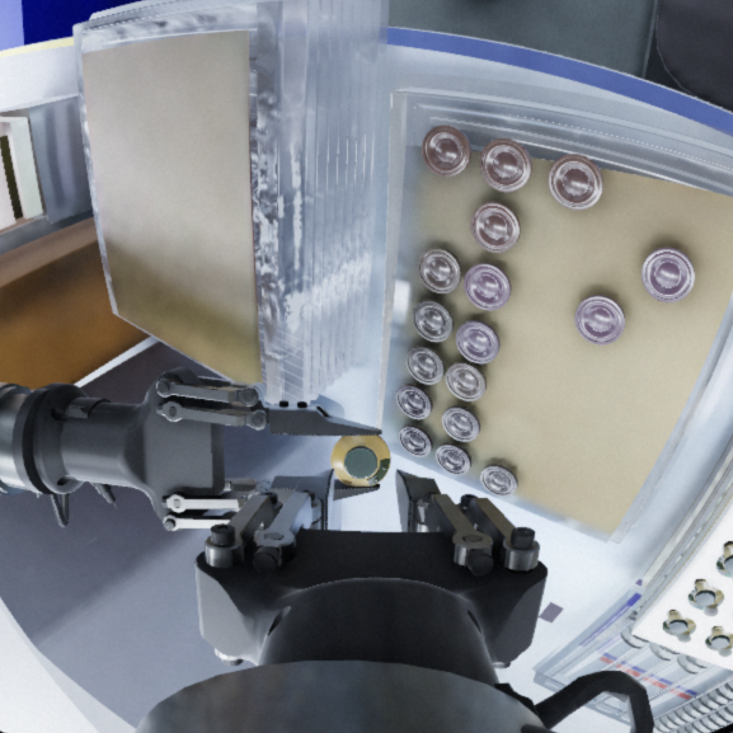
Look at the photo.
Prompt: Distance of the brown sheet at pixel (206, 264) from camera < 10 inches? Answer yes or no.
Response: No.

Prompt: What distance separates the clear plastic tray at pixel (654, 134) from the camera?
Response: About 8.9 inches.

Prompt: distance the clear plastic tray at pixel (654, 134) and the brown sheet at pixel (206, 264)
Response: About 12.7 inches.

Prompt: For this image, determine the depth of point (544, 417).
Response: About 14.0 inches.

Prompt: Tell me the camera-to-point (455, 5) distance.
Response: About 25.9 inches.

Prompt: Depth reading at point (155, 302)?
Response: About 17.2 inches.

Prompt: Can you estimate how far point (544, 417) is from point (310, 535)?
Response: About 10.4 inches.

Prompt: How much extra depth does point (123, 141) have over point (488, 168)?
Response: About 2.8 inches.

